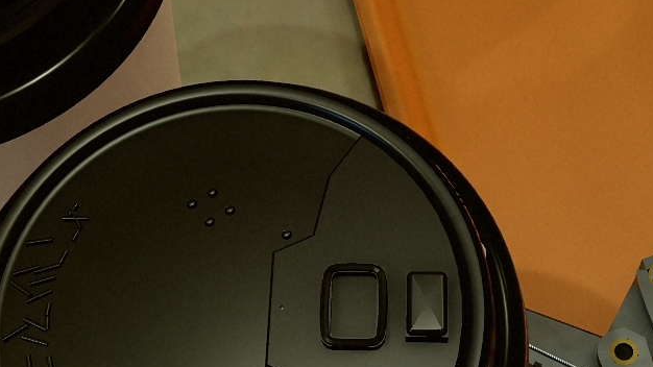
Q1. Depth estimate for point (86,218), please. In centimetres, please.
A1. 18.4 centimetres.

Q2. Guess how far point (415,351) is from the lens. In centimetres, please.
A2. 17.2 centimetres.

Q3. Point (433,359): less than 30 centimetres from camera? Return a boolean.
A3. True

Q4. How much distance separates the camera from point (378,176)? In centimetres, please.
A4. 18.4 centimetres.

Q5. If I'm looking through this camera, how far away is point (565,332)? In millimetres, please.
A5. 258 millimetres.

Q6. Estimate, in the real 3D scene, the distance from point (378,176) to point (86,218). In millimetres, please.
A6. 46 millimetres.

